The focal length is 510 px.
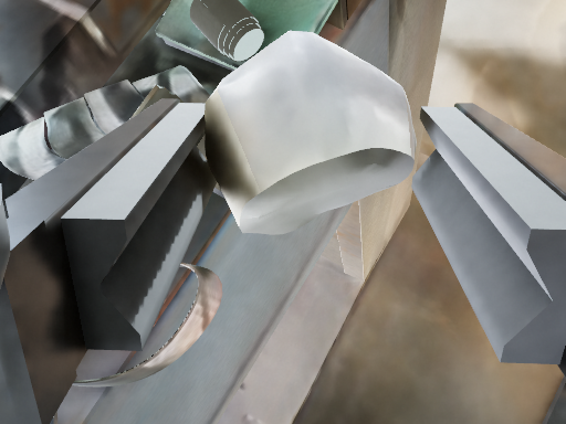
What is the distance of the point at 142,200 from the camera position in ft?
0.21

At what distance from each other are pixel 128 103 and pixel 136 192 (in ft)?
0.98

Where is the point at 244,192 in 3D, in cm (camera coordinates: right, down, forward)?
(-0.7, -0.4, 9.5)

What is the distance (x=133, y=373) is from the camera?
288mm

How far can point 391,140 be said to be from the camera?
10.1 cm

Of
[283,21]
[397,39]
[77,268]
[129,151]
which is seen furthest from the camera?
[397,39]

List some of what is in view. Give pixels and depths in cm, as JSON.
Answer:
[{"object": "small grey cylinder", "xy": [215, 23], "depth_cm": 33.4}]

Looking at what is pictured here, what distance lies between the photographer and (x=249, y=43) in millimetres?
358

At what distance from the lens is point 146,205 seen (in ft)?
0.22

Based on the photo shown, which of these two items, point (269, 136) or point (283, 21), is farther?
point (283, 21)

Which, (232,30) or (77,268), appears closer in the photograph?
(77,268)

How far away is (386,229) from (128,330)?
3.312 feet

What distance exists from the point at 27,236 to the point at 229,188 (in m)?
0.06

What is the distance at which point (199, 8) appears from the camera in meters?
0.34

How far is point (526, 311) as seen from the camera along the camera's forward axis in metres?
0.06

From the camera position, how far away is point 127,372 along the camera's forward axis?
0.28 meters

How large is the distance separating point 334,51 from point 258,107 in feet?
0.07

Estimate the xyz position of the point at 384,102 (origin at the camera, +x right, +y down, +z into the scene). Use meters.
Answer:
(0.021, -0.023, 0.105)
